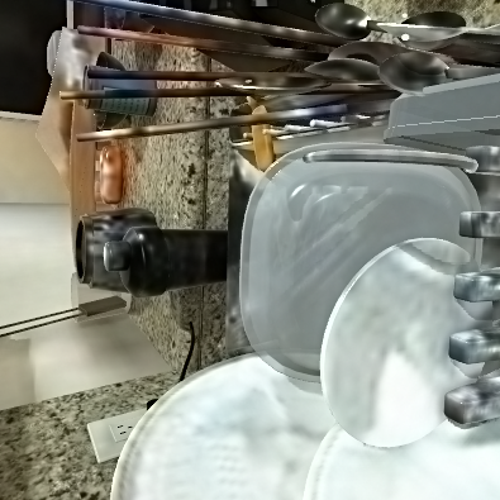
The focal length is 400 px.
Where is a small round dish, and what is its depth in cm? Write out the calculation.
Location: (394, 325)
Edge pixels: (340, 425), (471, 255)
Span in the image = sqrt((471 - 340)^2 + (425 - 255)^2) = 215 px
Actual span: about 12.8 cm
Depth = focal length * actual span / span in the image = 400 * 12.8 / 215 = 23.8 cm
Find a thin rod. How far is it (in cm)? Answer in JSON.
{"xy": [238, 23], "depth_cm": 25.0}
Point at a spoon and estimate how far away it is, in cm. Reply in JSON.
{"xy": [360, 70], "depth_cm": 19.7}
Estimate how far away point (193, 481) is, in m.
0.271
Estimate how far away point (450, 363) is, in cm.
25.2
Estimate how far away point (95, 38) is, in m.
1.409
